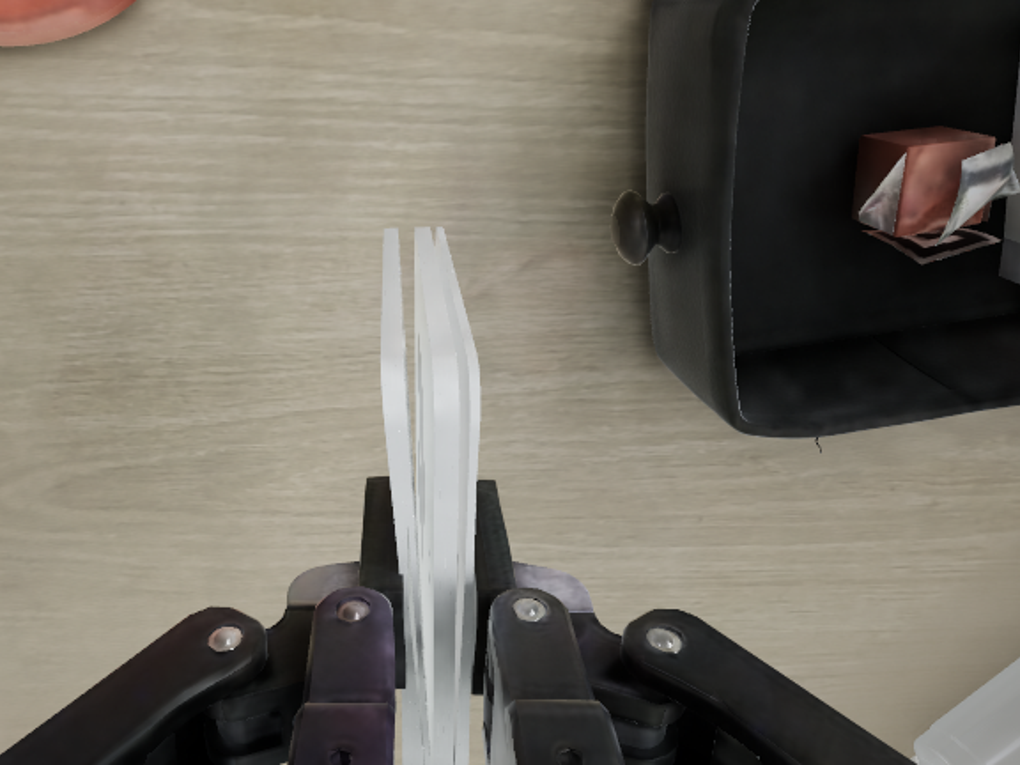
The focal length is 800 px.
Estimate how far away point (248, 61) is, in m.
0.27
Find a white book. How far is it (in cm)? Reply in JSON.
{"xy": [454, 397], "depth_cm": 11.8}
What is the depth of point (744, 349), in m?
0.30
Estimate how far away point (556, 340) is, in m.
0.31
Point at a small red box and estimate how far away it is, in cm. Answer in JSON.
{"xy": [911, 170], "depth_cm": 25.2}
